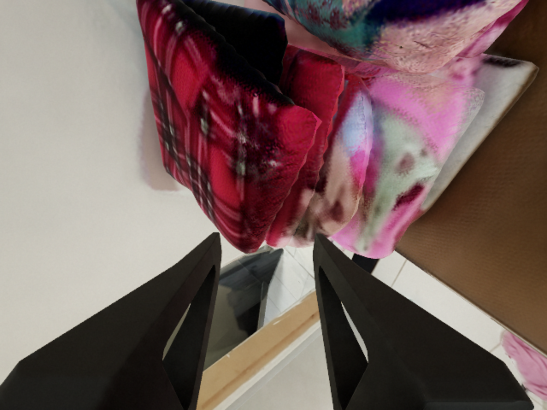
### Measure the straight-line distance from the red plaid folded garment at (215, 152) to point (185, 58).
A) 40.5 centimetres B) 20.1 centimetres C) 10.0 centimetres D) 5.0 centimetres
D)

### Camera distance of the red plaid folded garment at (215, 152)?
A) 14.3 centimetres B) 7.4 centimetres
A)

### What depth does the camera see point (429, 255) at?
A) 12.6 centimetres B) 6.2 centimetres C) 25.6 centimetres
C)

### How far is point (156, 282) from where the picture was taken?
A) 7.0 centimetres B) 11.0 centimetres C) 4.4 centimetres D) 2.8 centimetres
A)

